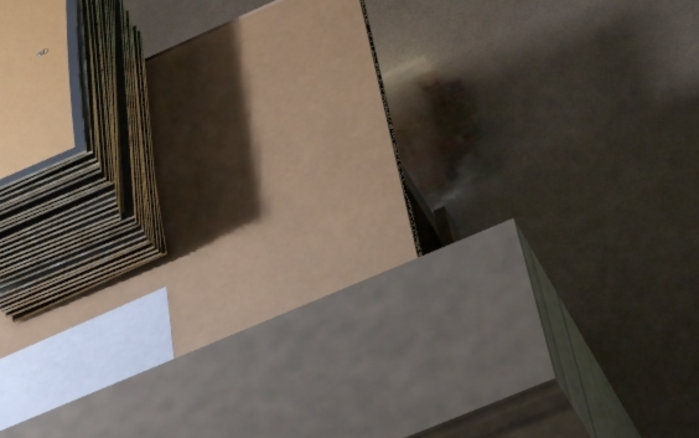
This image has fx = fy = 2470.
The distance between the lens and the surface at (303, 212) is 4.12 m.
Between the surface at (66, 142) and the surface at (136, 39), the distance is 0.55 m.
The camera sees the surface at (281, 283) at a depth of 4.04 m.
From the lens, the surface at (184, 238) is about 4.21 m away.
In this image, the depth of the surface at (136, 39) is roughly 4.55 m.
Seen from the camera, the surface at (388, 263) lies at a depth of 3.96 m.
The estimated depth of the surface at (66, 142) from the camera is 4.04 m.
